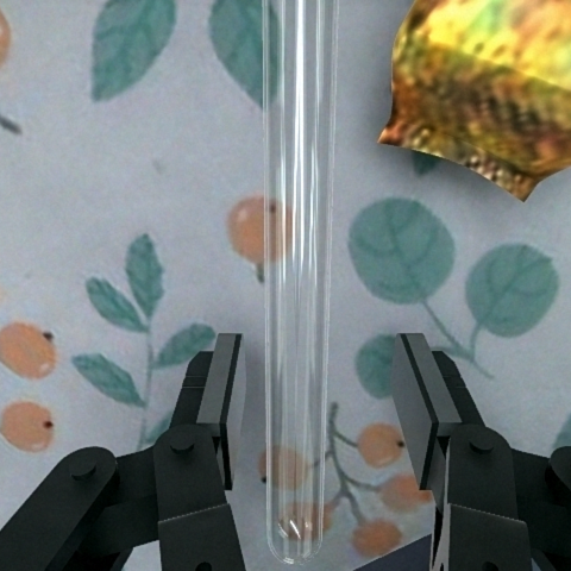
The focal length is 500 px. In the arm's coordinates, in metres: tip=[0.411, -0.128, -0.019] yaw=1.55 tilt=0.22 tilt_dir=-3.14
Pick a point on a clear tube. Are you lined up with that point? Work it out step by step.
Clear tube: pixel (305, 135)
Going straight down, the gripper lands at: (318, 357)
Gap right in the picture ≈ -0.005 m
Gap up in the picture ≈ 0.063 m
Picture right, in the arm's axes = (cos(yaw), sin(yaw)) = (cos(1.55), sin(1.55)) = (0.021, 1.000)
Picture up, in the arm's axes = (-sin(yaw), cos(yaw)) = (-1.000, 0.021)
Move = gap right × picture right + gap up × picture up = -0.005 × (0.021, 1.000) + 0.063 × (-1.000, 0.021) = (-0.063, -0.004) m
New position = tip + move = (0.411, -0.128) + (-0.063, -0.004) = (0.348, -0.132) m
Distance to move = √((-0.063)² + (-0.004)²) = 0.063 m
Lined up (within 0.02 m)? 0.063 ≥ 0.02, so no
